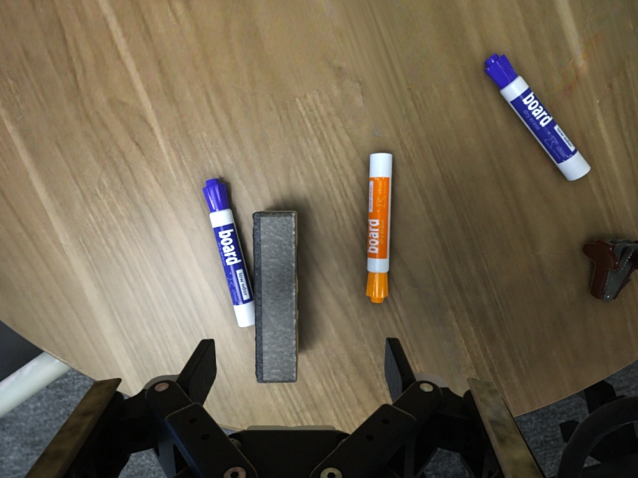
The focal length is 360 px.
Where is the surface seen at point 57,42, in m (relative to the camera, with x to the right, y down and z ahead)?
(-0.204, -0.153, 0.283)

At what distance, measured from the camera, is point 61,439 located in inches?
4.29

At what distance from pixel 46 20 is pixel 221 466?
13.68 inches

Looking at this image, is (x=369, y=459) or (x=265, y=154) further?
(x=265, y=154)

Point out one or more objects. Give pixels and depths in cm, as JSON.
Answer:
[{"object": "orange marker", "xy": [379, 225], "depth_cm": 28.8}, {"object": "blue marker", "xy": [242, 307], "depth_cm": 29.0}, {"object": "grey block", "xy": [271, 282], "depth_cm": 25.5}, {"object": "staple remover", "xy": [623, 257], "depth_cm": 30.1}]

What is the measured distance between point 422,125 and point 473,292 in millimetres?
149

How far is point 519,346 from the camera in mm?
320

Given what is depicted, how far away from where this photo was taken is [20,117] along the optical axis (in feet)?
0.941

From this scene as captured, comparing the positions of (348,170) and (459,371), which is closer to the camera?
(348,170)

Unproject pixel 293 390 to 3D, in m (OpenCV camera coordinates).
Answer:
(-0.023, 0.132, 0.316)

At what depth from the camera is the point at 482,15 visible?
29.3 cm

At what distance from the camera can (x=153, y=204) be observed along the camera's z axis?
297 millimetres

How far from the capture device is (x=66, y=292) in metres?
0.301

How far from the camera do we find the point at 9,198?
0.292m

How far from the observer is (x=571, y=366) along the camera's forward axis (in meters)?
0.324

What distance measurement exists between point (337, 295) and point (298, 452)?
20.1cm

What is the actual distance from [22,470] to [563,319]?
1446mm
